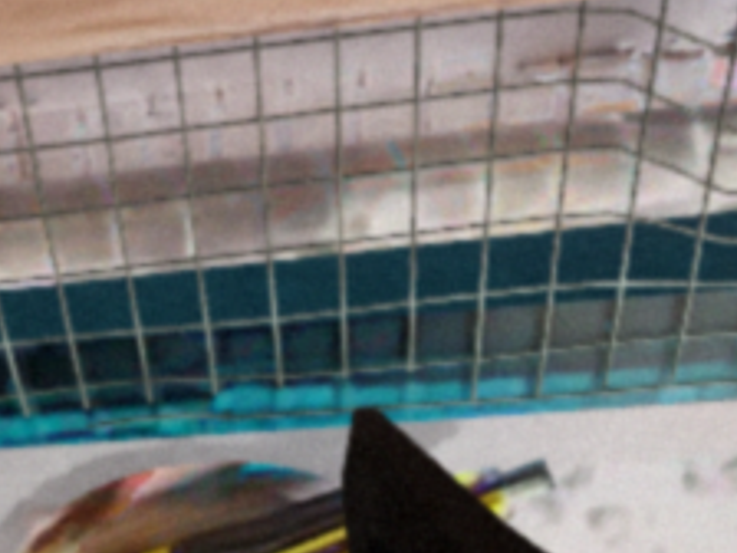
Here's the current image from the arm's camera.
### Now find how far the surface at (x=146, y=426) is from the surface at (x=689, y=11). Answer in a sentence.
Taking depth into account, the surface at (x=689, y=11) and the surface at (x=146, y=426) are 7 inches apart.

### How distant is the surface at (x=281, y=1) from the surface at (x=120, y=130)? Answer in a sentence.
The surface at (x=120, y=130) and the surface at (x=281, y=1) sit about 3 inches from each other.

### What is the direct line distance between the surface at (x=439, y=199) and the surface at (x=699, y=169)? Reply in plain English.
Straight-line distance, the surface at (x=439, y=199) to the surface at (x=699, y=169): 2 inches.

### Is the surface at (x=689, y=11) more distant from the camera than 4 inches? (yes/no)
Yes

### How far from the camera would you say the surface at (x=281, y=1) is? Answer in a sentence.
The surface at (x=281, y=1) lies at roughly 7 inches from the camera.

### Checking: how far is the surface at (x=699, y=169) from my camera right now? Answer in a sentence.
From the viewpoint of this photo, the surface at (x=699, y=169) is 9 inches away.

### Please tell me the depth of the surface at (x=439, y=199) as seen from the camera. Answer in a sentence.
The depth of the surface at (x=439, y=199) is 8 inches.

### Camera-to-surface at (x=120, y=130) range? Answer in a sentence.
Measured from the camera, the surface at (x=120, y=130) is 9 inches away.

